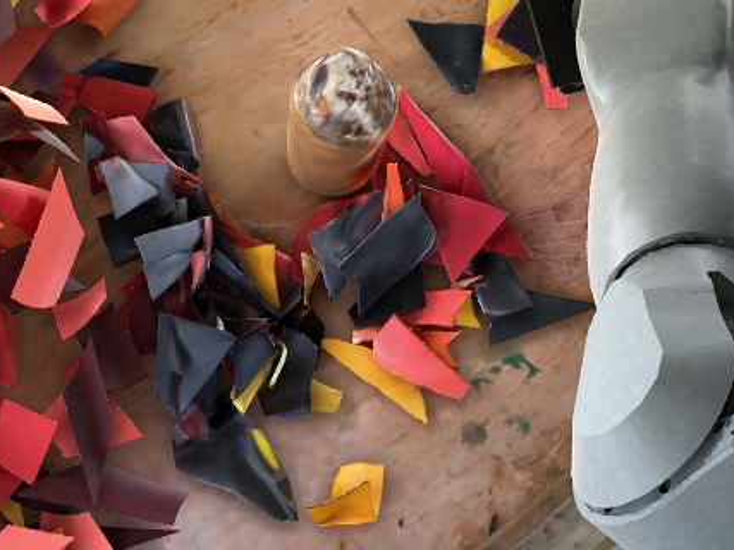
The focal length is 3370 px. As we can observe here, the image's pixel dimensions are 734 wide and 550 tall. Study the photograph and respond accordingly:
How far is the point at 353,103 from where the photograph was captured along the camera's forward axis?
7.044 ft

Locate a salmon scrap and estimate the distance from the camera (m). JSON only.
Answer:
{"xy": [439, 308], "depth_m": 2.192}

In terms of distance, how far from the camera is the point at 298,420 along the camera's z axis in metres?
2.16

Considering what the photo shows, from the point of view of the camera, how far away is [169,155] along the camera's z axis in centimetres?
222.6

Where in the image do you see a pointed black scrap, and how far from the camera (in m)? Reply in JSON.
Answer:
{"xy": [550, 313], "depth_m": 2.203}

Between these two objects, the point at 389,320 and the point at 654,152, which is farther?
the point at 389,320

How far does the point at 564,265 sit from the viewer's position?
2225mm

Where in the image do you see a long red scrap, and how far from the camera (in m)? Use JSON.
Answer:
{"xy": [442, 152], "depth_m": 2.252}

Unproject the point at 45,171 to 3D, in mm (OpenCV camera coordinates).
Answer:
(-210, -68, 2201)

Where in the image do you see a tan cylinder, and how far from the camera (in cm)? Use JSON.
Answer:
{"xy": [351, 124], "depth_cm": 215.5}

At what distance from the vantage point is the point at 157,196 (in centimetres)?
218.2

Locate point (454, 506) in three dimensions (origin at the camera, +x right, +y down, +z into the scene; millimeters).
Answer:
(56, 146, 2133)

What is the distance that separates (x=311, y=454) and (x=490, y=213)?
206 millimetres

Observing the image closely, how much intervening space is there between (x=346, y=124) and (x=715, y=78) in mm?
404

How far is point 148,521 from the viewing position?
6.936 ft

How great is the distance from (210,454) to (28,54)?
324mm

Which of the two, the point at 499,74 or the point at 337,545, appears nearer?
the point at 337,545

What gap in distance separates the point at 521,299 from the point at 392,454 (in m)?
0.14

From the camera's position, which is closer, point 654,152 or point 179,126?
point 654,152

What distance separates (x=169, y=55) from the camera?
228.5 centimetres

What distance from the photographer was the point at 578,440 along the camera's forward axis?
1.60 meters
